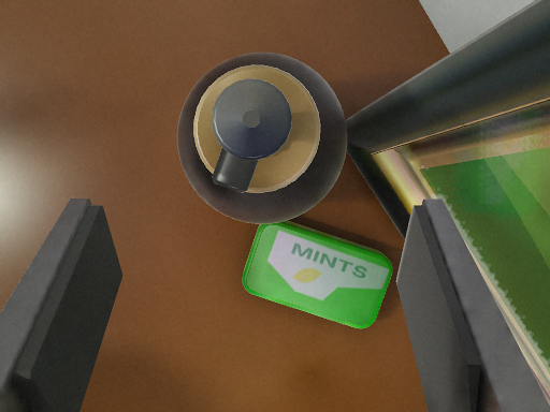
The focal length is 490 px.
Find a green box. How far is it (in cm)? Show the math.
Position in the image: (350, 293)
Edge pixels: (250, 250), (384, 295)
Size in pixels = √((384 − 250)² + (295 − 250)²) = 141 px
True size ≈ 8.7 cm
Depth = focal length × true size / size in pixels = 490 × 8.7 / 141 = 30.2 cm
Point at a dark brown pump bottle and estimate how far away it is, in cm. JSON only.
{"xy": [288, 115], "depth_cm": 11.1}
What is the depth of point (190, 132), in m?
0.19
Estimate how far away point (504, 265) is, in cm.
25.2
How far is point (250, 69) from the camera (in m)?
0.14
